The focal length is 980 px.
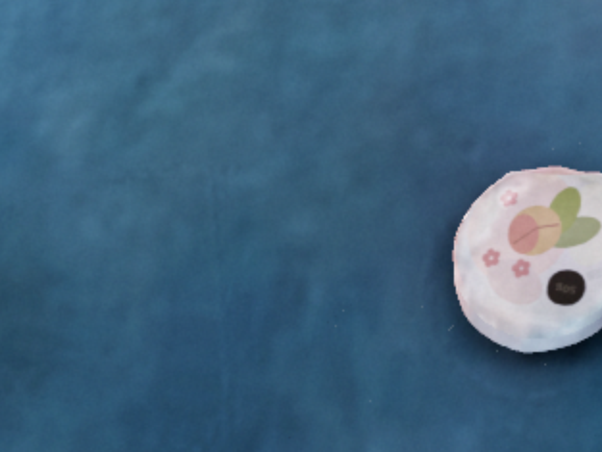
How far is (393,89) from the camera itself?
1.554 ft

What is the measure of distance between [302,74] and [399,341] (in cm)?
15.0

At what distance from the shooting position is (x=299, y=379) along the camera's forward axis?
42.5cm

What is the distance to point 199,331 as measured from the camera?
1.469 ft

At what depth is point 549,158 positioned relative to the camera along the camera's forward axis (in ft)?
1.44

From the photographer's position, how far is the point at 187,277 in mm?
461

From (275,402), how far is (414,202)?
109mm

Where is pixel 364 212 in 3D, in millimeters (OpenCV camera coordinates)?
(29, -6, 450)

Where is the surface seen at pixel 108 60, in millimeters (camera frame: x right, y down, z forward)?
(-105, -90, 530)

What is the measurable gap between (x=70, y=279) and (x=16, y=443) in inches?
3.29

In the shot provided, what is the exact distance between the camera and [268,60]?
50.1 cm

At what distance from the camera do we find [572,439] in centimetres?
38.5

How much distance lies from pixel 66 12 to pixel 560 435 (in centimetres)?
35.3

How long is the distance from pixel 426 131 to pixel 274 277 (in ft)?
0.32

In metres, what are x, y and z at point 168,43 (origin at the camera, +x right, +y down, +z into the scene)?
(-0.071, -0.098, 0.524)

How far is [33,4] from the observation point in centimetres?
56.4

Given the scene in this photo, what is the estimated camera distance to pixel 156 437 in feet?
1.42

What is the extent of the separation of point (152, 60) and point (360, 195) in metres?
0.15
